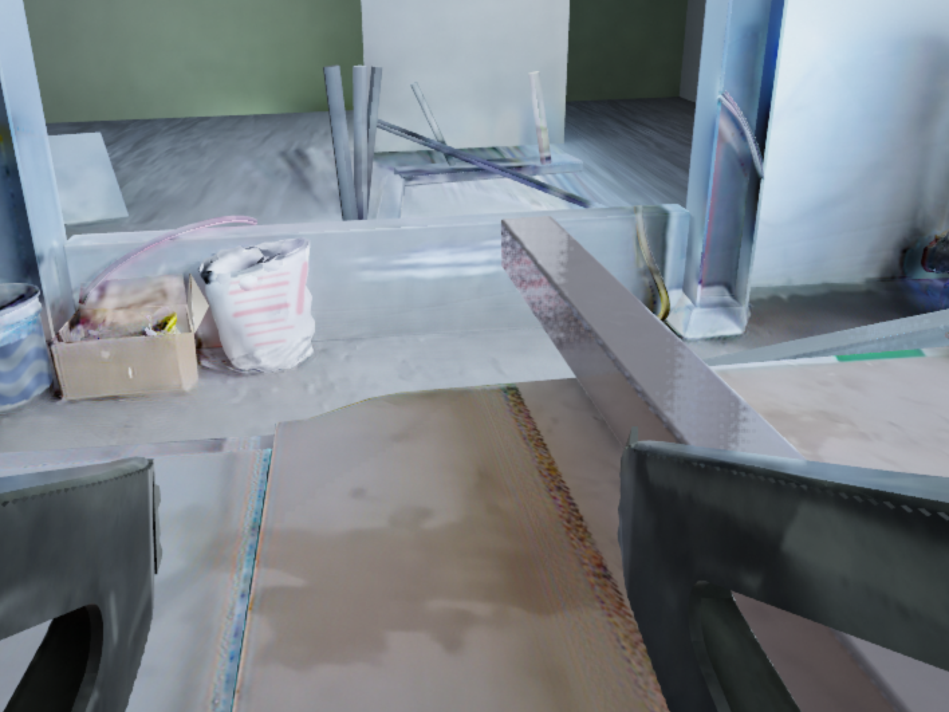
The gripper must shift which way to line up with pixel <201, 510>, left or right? Left.
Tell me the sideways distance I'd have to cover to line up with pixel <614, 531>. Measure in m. 0.120 meters to the right.
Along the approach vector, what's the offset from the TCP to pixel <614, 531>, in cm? 28.2 centimeters.
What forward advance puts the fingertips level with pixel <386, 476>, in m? 0.338 meters.
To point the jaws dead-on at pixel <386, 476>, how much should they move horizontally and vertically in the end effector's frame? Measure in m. 0.003 meters to the right; 0.164 meters down.
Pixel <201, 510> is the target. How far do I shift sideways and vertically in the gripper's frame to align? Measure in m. 0.102 meters to the left; 0.176 meters down.
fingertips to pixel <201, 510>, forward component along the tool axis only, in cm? 32.1 centimeters.
